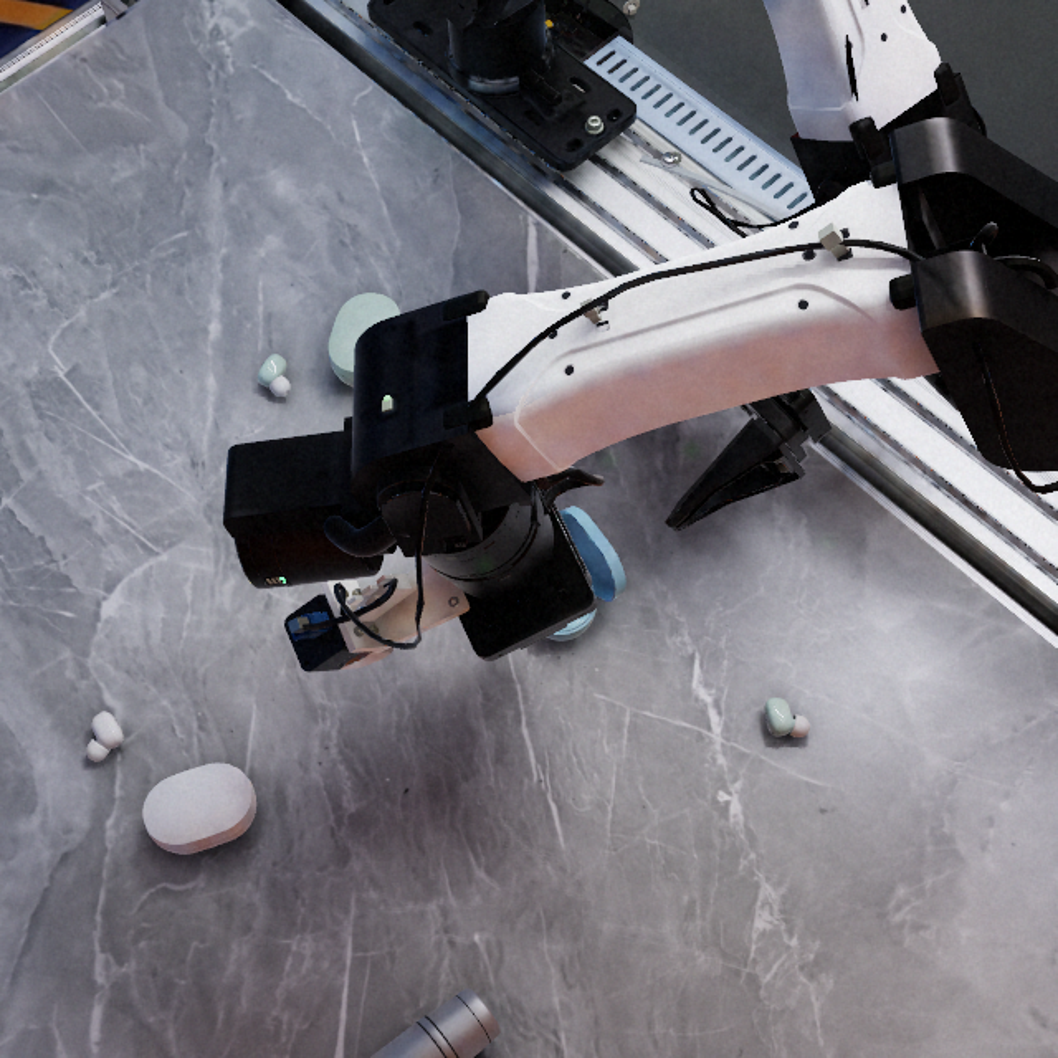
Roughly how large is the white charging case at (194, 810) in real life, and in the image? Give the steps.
Actual span ≈ 6.0 cm
Endpoints: (145, 827), (254, 790)
Span in pixels = sqrt((254 - 145)^2 + (827 - 790)^2) = 115 px
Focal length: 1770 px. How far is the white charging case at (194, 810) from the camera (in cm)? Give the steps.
Distance = focal length * actual span / span in pixels = 1770 * 6.0 / 115 = 92.3 cm
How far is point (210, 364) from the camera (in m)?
1.109
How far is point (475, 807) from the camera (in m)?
0.963
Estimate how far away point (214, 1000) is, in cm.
91.9
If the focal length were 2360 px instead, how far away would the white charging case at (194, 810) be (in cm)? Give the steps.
Distance = focal length * actual span / span in pixels = 2360 * 6.0 / 115 = 123.1 cm
